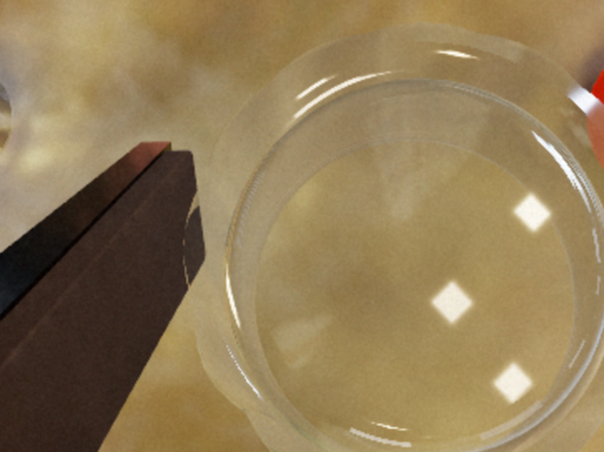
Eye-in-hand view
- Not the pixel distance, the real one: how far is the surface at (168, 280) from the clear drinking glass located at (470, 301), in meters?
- 0.033 m
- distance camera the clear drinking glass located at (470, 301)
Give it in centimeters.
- 7.6 cm
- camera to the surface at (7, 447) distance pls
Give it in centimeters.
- 4.8 cm
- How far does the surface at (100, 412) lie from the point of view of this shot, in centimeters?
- 6.2 cm
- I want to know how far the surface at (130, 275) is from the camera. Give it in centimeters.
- 6.8 cm
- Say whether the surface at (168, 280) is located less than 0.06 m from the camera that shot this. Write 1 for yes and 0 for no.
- 0
